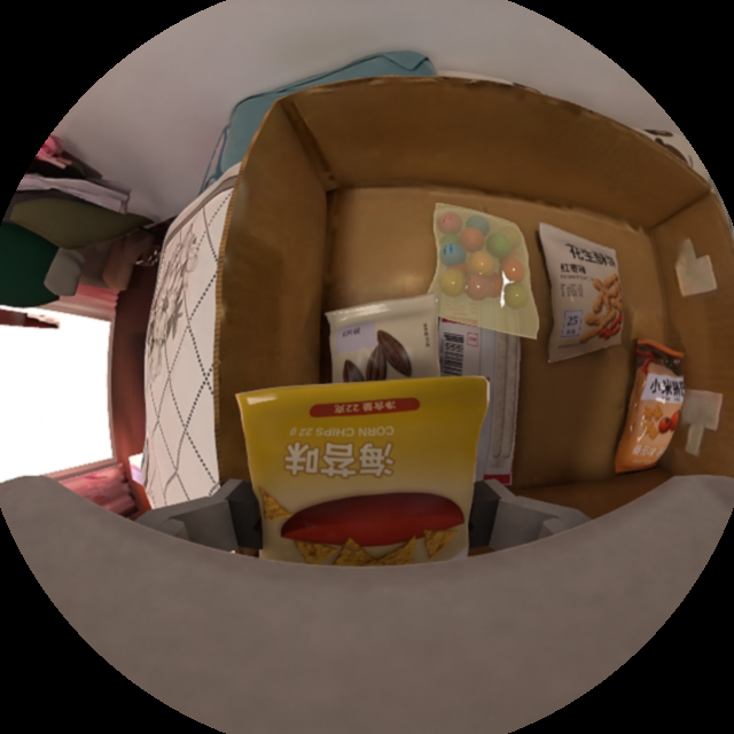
Q1. Need depth of the surface at (496, 187) from the camera.
A1. approx. 17.3 centimetres

Q2. Find the depth of the orange snack bag at (655, 429).
A2. approx. 12.4 centimetres

Q3. Between the white cookie packet at (595, 280) and the surface at (522, 211), what's closest to the camera?
A3. the white cookie packet at (595, 280)

